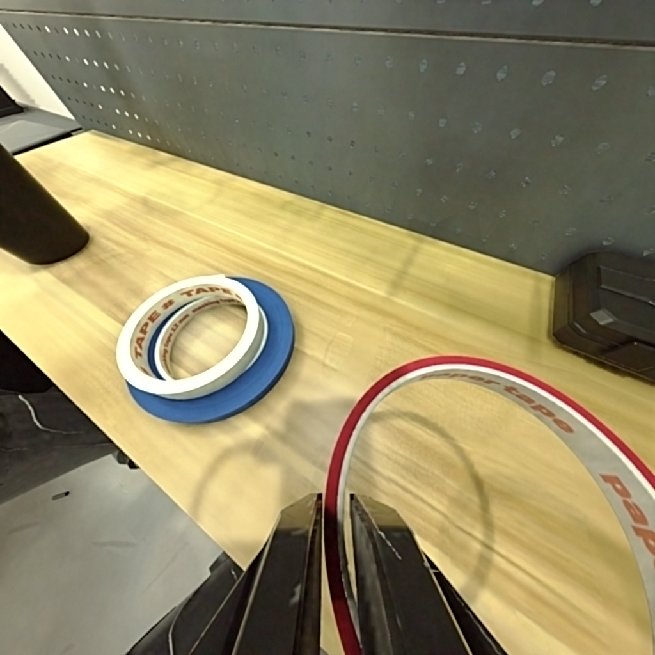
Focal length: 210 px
**What depth does the camera see the white tape roll at (152, 316) at? No need to be exact. Write numbers in words.**
fifteen centimetres

**What depth does the camera see the blue tape roll at (223, 404) at? No need to be exact. Write numbers in words.**
thirteen centimetres

**What depth does the camera see the red tape roll at (564, 420) at? No need to be exact. Write numbers in words.**
six centimetres

**What depth does the camera see the spot at pixel (66, 540) at? No need to be exact. Write numbers in words.**
fifty-four centimetres

**What depth does the camera see the spot at pixel (253, 90) at? No need to be exact. Write numbers in words.**
twenty-one centimetres

**What depth does the camera see the spot at pixel (123, 345) at? No need to be exact. Write numbers in words.**
thirteen centimetres

